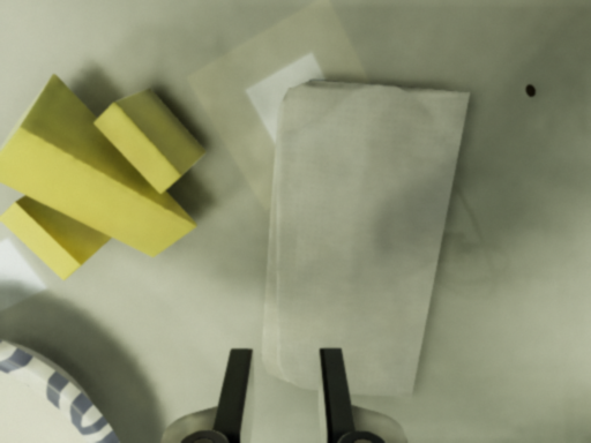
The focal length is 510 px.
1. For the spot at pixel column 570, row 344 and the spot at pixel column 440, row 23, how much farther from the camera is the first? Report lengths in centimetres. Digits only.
3.7
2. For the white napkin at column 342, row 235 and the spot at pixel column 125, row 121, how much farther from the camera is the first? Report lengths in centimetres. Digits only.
3.5
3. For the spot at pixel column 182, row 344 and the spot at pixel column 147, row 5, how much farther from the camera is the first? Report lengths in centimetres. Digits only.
4.8
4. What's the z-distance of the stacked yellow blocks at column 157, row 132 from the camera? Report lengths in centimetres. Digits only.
16.3
